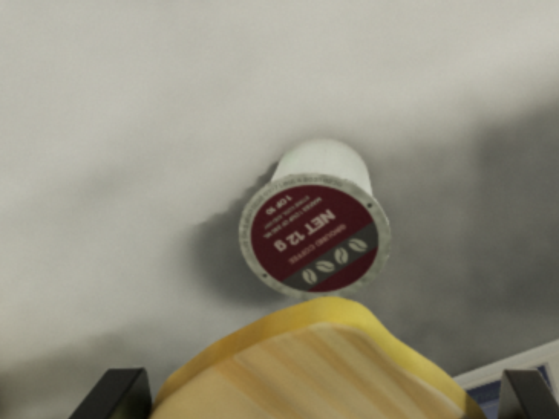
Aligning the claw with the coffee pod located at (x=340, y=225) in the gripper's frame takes 1 mm right and 17 mm up.
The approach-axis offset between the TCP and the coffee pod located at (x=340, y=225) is 69 mm.
